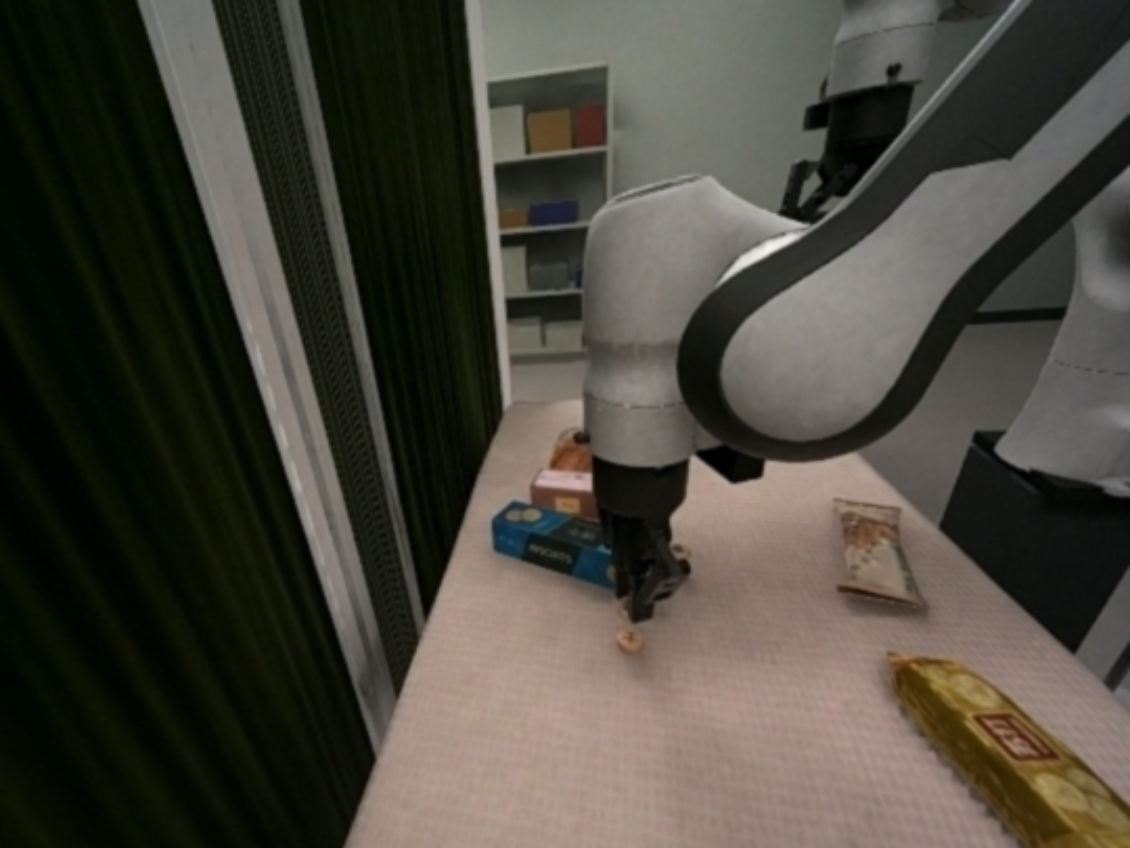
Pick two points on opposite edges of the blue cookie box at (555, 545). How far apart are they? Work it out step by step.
Actual size ~ 7.1 cm
Endpoints: (548, 569), (566, 513)
Apparent size = sqrt((566 - 548)**2 + (569 - 513)**2) = 59 px
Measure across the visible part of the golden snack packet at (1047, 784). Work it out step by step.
Actual size ~ 6.3 cm
Endpoints: (1009, 826), (1075, 756)
Apparent size = sqrt((1075 - 1009)**2 + (826 - 756)**2) = 96 px
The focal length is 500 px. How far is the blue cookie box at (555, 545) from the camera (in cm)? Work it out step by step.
Distance from the camera = focal length * actual size / apparent size = 500 * 7.1 / 59 = 60.2 cm
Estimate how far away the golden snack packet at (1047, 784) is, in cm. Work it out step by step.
Distance from the camera = focal length * actual size / apparent size = 500 * 6.3 / 96 = 32.8 cm
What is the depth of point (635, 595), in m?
0.44
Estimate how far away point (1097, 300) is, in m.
0.58
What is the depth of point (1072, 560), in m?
0.68
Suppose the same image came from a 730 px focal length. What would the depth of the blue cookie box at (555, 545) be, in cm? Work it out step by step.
Distance from the camera = focal length * actual size / apparent size = 730 * 7.1 / 59 = 87.8 cm
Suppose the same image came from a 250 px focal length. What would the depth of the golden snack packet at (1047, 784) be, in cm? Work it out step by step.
Distance from the camera = focal length * actual size / apparent size = 250 * 6.3 / 96 = 16.4 cm
